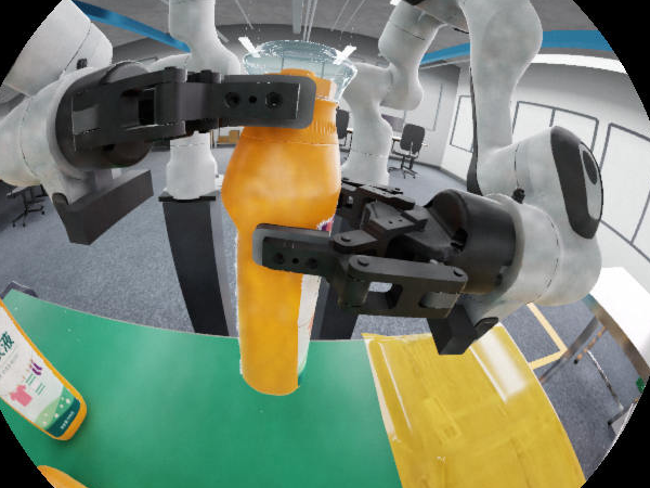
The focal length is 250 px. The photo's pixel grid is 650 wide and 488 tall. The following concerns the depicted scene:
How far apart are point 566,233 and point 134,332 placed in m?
0.55

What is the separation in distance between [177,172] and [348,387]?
0.61m

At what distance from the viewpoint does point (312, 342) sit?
355 millimetres

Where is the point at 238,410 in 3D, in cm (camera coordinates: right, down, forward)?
(-10.4, 20.4, 24.0)

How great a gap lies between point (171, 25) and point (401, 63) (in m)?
0.54

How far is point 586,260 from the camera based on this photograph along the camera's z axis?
13.0cm

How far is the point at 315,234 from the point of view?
0.12m

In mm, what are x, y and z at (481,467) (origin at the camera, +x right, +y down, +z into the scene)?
(207, 286, 174)

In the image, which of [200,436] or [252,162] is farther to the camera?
[200,436]

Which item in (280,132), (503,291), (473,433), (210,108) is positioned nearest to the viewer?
(210,108)

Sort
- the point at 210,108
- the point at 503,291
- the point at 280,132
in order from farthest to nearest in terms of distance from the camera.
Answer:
the point at 503,291 → the point at 280,132 → the point at 210,108

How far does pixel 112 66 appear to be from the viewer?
77 millimetres

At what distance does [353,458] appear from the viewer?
20.6 cm

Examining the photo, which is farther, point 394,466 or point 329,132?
point 394,466

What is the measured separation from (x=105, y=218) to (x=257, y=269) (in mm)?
121

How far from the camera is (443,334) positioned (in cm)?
16.7

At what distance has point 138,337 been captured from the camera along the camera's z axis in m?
0.29

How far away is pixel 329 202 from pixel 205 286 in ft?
2.39

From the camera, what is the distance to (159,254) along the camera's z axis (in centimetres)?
155.3

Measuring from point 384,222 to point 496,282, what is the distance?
9.6cm

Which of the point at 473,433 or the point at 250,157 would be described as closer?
the point at 250,157

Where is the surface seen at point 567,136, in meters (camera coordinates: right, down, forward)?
(0.217, -0.097, 0.127)

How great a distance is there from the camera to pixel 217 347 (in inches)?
12.37
